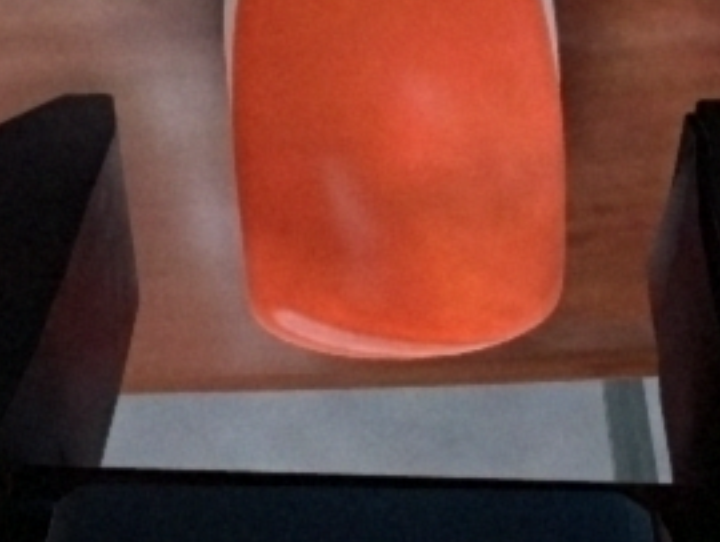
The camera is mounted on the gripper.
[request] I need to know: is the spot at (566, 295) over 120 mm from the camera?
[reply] Yes.
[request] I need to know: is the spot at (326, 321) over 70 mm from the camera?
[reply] Yes.
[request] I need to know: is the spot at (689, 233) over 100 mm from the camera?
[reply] Yes.
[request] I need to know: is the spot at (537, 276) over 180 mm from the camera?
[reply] No.
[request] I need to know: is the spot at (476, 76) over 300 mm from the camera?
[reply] No.
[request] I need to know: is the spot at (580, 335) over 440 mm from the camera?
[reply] No.
